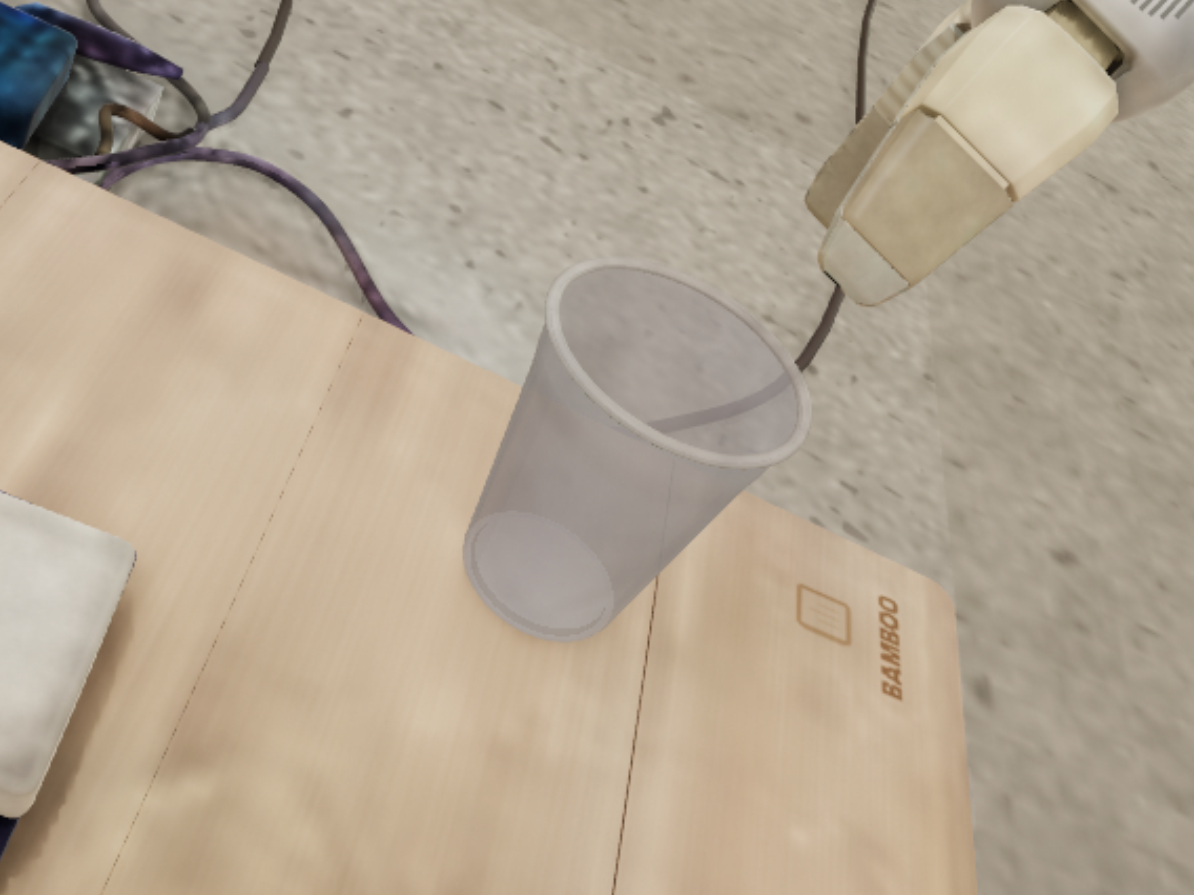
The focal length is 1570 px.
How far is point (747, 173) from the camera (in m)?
1.99
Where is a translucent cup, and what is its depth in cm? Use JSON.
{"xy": [562, 498], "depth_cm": 55.6}
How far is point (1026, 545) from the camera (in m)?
1.62
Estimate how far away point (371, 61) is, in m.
1.81
